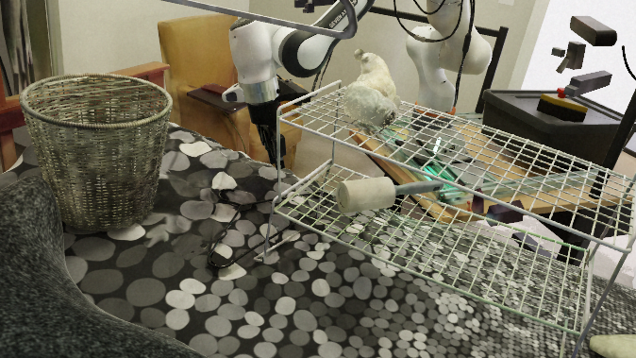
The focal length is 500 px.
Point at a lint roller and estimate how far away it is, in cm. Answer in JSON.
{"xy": [375, 198], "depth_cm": 96.2}
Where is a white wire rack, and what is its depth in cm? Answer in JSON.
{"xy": [599, 242], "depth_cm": 65.4}
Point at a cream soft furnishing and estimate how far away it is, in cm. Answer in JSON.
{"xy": [625, 352], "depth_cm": 91.5}
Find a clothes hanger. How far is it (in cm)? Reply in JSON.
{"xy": [345, 1], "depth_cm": 72.0}
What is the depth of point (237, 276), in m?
1.023
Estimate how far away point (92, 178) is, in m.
0.985
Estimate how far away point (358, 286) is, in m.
1.033
